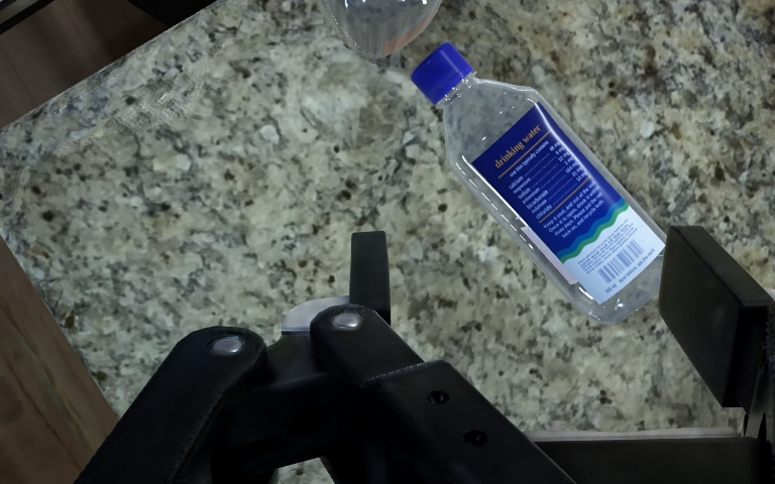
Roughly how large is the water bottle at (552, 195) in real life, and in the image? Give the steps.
Real size ≈ 15.7 cm
Endpoints: (454, 86), (648, 301)
Size in pixels = √((648 − 454)² + (301 − 86)²) = 290 px
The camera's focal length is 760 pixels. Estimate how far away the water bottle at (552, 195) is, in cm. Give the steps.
Depth = focal length × real size ÷ size in pixels = 760 × 15.7 ÷ 290 = 41.1 cm
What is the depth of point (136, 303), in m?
0.47
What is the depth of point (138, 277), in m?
0.47
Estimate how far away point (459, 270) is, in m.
0.47
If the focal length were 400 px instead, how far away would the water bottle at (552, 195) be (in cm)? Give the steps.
Depth = focal length × real size ÷ size in pixels = 400 × 15.7 ÷ 290 = 21.7 cm
